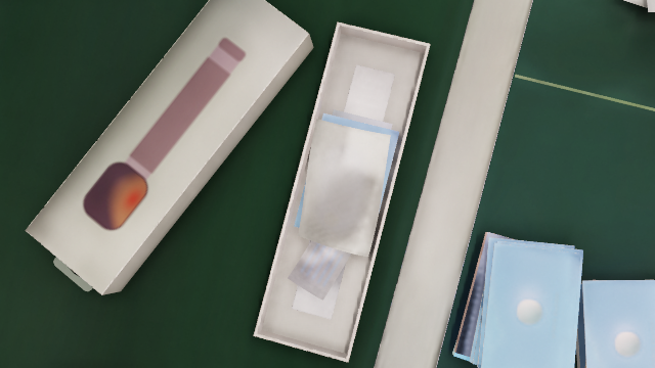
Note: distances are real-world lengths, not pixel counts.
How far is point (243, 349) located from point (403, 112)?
0.213 m

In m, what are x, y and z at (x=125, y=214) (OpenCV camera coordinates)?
(-0.144, 0.022, 0.471)

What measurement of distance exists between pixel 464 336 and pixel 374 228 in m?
0.097

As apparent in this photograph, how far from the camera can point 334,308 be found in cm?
47.7

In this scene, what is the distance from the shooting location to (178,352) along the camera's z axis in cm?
49.7

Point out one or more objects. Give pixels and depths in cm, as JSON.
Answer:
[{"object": "watch box", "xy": [242, 81], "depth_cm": 47.3}, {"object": "boxed blue leaflet", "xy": [391, 150], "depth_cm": 48.0}, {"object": "boxed white packet", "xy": [350, 192], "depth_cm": 46.9}, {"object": "boxed small pale sachet", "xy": [326, 261], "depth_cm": 47.4}, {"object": "open white box", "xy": [365, 65], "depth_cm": 49.2}]

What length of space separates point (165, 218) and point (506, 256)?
0.240 metres

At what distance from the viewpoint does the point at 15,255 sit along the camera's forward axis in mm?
513

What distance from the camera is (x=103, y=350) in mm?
501

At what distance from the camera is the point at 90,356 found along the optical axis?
50.2cm

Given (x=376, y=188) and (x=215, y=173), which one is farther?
(x=215, y=173)

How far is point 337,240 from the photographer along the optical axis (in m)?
0.468

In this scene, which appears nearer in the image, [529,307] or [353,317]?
[529,307]

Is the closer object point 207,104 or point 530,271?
point 530,271

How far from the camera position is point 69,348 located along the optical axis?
0.503m

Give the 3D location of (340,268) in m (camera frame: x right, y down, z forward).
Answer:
(0.009, 0.061, 0.474)

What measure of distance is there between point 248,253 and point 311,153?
0.091 meters

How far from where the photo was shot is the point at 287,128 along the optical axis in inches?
19.93
